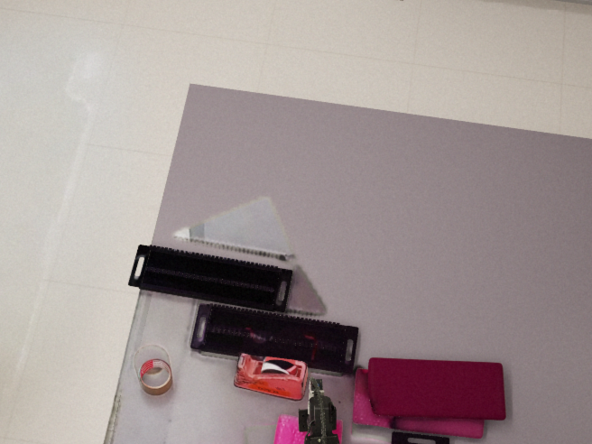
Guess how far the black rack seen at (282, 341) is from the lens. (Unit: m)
3.29 metres

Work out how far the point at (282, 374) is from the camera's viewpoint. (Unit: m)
3.16 metres

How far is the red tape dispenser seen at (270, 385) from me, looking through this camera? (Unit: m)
3.19 metres

